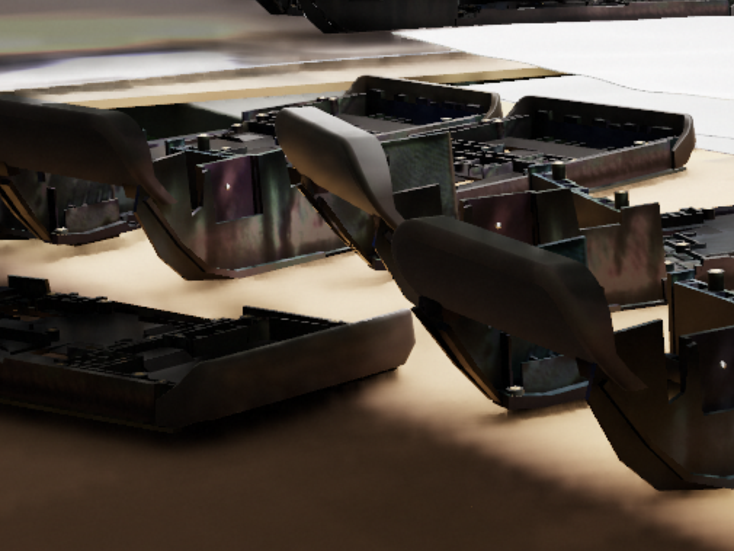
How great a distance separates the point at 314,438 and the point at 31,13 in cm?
73.8

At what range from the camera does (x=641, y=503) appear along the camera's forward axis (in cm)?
61.3

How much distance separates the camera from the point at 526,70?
47.42 inches

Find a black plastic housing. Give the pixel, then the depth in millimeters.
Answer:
(179, 212), 819 millimeters

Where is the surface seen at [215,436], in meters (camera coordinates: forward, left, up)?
(0.674, 0.033, -0.035)

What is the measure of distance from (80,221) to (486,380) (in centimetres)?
24.0

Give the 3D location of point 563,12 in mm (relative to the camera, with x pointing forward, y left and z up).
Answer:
(1327, -83, 112)

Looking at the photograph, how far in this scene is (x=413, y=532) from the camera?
0.601m

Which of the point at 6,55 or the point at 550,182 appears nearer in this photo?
the point at 550,182

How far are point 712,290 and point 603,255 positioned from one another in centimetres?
8.3

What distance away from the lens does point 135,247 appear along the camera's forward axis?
0.888 meters

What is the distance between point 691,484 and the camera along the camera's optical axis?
61.7 cm

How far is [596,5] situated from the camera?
135.9 centimetres

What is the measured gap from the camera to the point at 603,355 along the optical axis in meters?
0.598

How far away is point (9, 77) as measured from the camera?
1153 millimetres

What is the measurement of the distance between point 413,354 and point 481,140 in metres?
0.251
